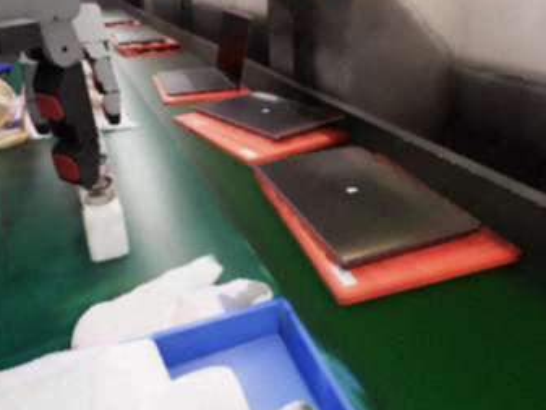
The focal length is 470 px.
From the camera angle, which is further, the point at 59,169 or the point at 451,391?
the point at 59,169

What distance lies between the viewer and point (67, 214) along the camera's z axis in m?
0.793

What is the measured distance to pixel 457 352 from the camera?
49.5 centimetres

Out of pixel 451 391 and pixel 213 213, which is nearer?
pixel 451 391

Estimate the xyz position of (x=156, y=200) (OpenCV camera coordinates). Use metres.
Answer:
(-0.195, -0.014, 0.827)

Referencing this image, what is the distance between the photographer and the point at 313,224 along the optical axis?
2.200 ft

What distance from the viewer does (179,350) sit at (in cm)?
48.8

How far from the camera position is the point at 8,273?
655mm

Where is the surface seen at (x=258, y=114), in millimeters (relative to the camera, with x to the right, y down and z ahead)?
(-31, -231, 1160)

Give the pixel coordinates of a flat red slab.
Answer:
(430, 268)

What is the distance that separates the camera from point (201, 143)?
1.081m

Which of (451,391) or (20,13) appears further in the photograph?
(451,391)

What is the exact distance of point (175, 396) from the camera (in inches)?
15.35

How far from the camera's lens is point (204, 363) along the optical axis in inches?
19.44

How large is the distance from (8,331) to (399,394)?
419 millimetres

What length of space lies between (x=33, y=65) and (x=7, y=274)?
47.3 centimetres

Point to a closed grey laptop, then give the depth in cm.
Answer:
(323, 193), 75.5 cm

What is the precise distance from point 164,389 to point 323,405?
13.6 centimetres
